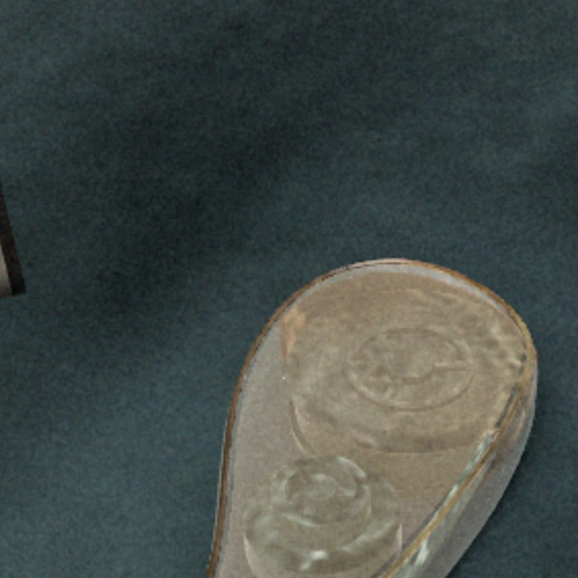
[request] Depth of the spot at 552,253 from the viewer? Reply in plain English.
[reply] I'd estimate 22.0 centimetres.
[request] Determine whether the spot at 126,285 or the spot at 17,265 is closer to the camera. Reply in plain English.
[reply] Closer: the spot at 17,265
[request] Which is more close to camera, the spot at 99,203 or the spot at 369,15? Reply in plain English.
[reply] The spot at 99,203 is the nearer one.
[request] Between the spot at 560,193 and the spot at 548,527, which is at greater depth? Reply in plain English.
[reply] The spot at 560,193 is the more distant one.
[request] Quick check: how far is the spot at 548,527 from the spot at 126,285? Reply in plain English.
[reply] About 8.3 centimetres.
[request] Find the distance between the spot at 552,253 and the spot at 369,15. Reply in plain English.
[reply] ~9.2 centimetres
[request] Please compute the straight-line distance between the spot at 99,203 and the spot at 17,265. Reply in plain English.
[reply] Roughly 8.2 centimetres.
